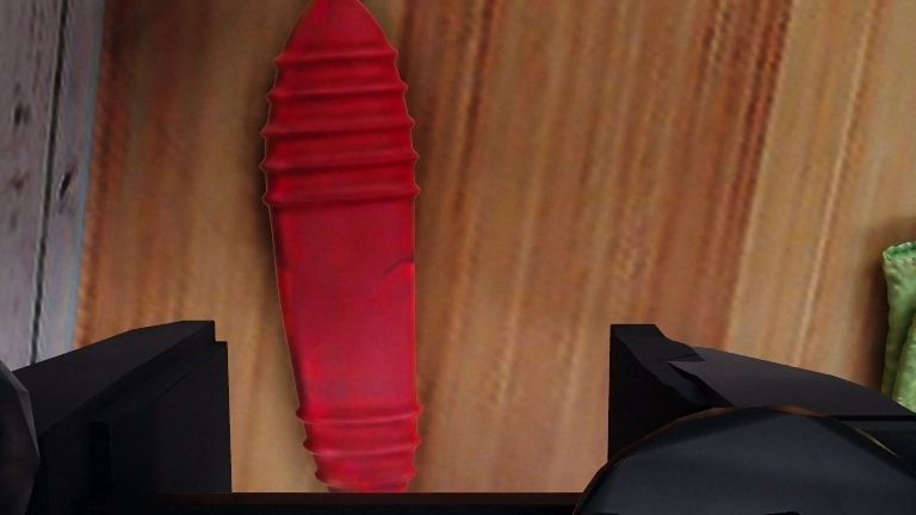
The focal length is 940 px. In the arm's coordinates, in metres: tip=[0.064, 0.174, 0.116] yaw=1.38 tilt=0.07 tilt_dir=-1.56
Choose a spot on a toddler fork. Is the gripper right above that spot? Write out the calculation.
Toddler fork: pixel (352, 370)
Where the gripper would land: (444, 352)
Offset right in the image ≈ -0.012 m
Offset up in the image ≈ 0.001 m
Image right, in the arm's axes = (cos(yaw), sin(yaw)) = (cos(1.38), sin(1.38)) = (0.190, 0.982)
Image up, in the arm's axes = (-sin(yaw), cos(yaw)) = (-0.982, 0.190)
Move = offset right · image right + offset up · image up = -0.012 · (0.190, 0.982) + 0.001 · (-0.982, 0.190) = (-0.003, -0.012) m
New position = tip + move = (0.064, 0.174) + (-0.003, -0.012) = (0.061, 0.162) m
Distance to move = √((-0.003)² + (-0.012)²) = 0.012 m
Lined up (within 0.02 m)? 0.012 < 0.02, so yes
